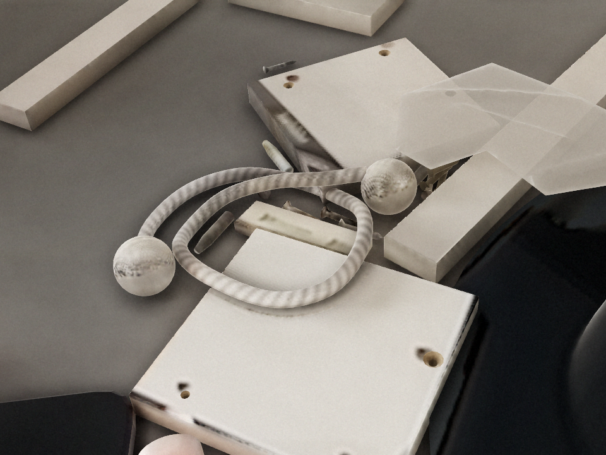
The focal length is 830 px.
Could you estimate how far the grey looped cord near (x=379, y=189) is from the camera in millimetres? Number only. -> 396
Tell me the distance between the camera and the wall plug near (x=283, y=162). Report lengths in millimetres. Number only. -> 441
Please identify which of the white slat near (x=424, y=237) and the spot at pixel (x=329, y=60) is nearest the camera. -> white slat near (x=424, y=237)
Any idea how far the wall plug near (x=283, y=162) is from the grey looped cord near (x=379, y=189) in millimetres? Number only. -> 67
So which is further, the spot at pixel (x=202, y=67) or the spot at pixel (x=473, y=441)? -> spot at pixel (x=202, y=67)
